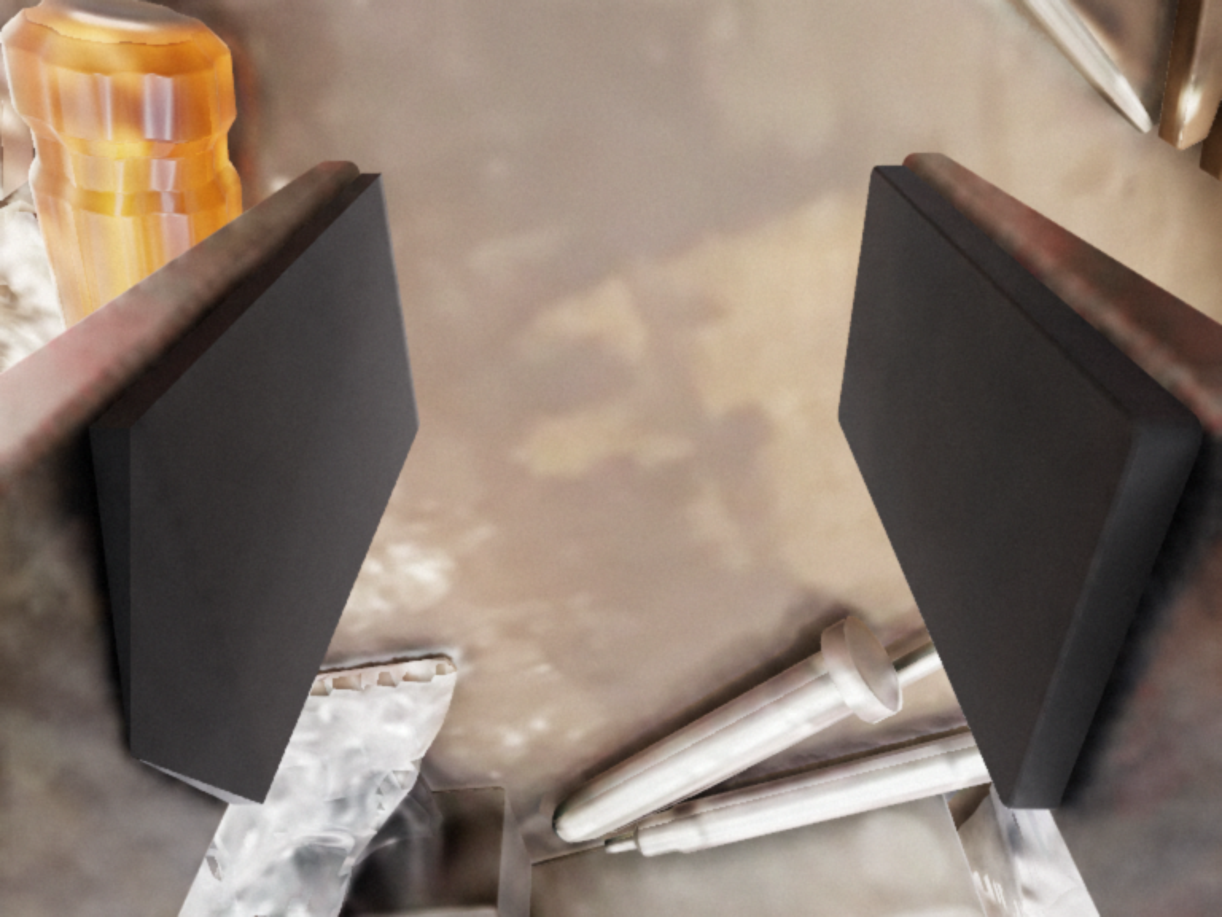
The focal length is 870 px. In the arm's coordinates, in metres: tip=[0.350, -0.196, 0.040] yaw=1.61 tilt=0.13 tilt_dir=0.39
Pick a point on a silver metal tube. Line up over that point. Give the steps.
Silver metal tube: at (917, 764)
Going straight down, the gripper lands at: (611, 108)
Offset right in the picture ≈ 0.086 m
Offset up in the picture ≈ -0.183 m
Picture right, in the arm's axes = (cos(yaw), sin(yaw)) = (cos(1.61), sin(1.61)) = (-0.039, 0.999)
Picture up, in the arm's axes = (-sin(yaw), cos(yaw)) = (-0.999, -0.039)
Move = offset right × picture right + offset up × picture up = 0.086 × (-0.039, 0.999) + (-0.183) × (-0.999, -0.039) = (0.179, 0.093) m
New position = tip + move = (0.350, -0.196) + (0.179, 0.093) = (0.529, -0.103) m
Distance to move = √(0.179² + 0.093²) = 0.202 m
Lined up already (within 0.02 m)? 0.202 ≥ 0.02, so no
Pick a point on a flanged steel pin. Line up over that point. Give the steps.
Flanged steel pin: at (847, 688)
Going straight down, the gripper lands at: (611, 108)
Offset right in the picture ≈ 0.053 m
Offset up in the picture ≈ -0.127 m
Picture right, in the arm's axes = (cos(yaw), sin(yaw)) = (cos(1.61), sin(1.61)) = (-0.039, 0.999)
Picture up, in the arm's axes = (-sin(yaw), cos(yaw)) = (-0.999, -0.039)
Move = offset right × picture right + offset up × picture up = 0.053 × (-0.039, 0.999) + (-0.127) × (-0.999, -0.039) = (0.125, 0.058) m
New position = tip + move = (0.350, -0.196) + (0.125, 0.058) = (0.475, -0.138) m
Distance to move = √(0.125² + 0.058²) = 0.138 m
Lined up already (within 0.02 m)? 0.138 ≥ 0.02, so no
